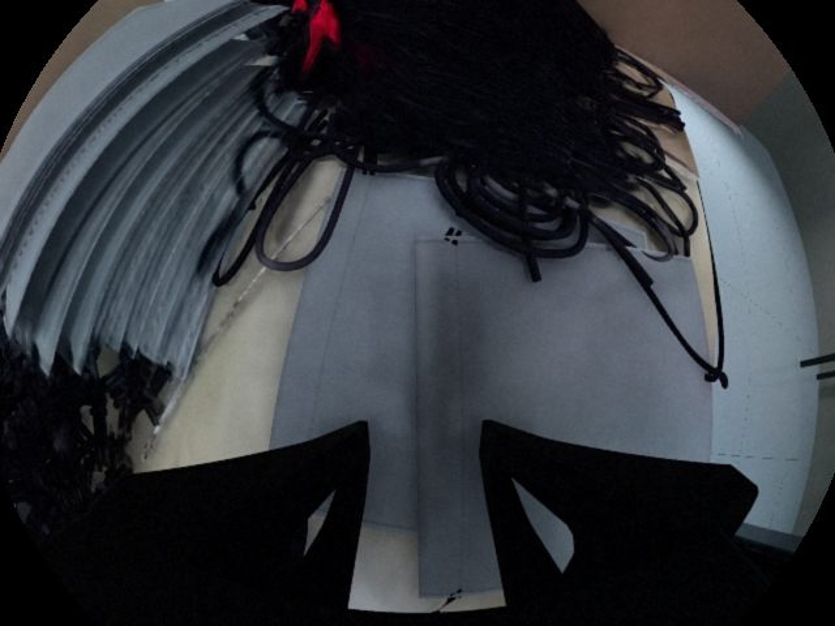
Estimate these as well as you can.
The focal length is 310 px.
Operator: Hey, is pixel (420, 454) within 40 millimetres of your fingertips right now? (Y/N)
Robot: Y
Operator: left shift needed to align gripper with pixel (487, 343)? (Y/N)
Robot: N
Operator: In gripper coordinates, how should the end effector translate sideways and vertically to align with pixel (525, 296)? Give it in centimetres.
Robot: To center pixel (525, 296) on the tool axis, the gripper moves 4 centimetres right and 4 centimetres up.
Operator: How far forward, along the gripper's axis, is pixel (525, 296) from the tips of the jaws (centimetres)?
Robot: In the pointing direction, the distance still to close between the jaws and pixel (525, 296) is 4 centimetres.
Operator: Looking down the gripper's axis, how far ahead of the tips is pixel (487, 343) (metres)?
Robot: Pixel (487, 343) lies ahead of the gripper tips, along the gripper axis, by 0.03 metres.
